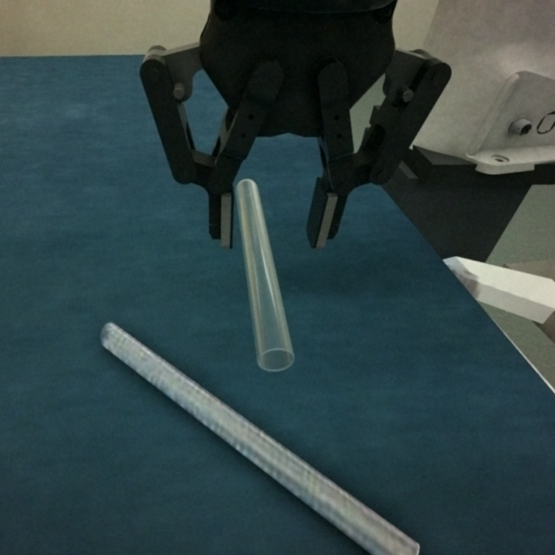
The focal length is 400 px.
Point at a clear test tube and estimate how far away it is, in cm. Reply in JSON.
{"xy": [270, 304], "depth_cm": 24.3}
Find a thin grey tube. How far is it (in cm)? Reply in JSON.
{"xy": [364, 531], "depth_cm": 16.0}
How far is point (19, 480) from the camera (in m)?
0.184
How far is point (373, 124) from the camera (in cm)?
20.9
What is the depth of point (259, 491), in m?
0.183
